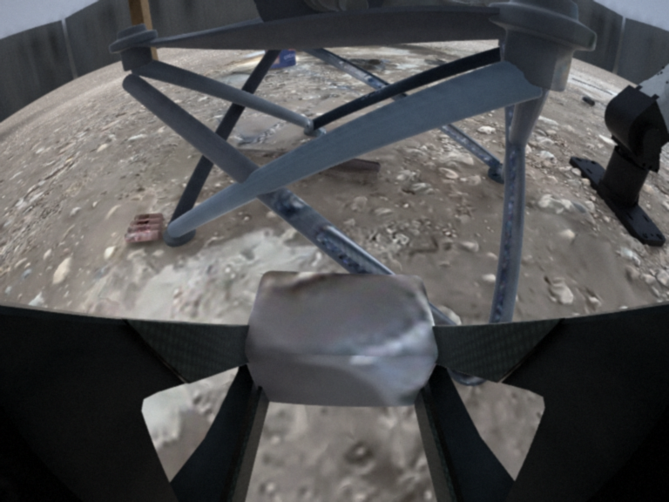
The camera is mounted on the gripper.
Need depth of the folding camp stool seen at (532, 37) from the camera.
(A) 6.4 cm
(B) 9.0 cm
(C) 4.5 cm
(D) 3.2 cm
A
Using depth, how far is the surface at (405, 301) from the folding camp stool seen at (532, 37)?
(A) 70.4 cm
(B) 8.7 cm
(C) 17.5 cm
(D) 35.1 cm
B
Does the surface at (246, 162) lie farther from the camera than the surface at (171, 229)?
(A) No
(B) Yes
A
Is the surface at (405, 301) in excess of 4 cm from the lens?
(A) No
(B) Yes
B
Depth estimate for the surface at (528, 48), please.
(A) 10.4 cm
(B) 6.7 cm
B
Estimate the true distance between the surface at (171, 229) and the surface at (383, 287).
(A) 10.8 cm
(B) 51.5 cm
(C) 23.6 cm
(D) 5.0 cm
C
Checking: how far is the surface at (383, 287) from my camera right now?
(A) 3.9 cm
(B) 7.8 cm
B
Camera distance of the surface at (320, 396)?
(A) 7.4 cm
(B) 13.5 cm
A
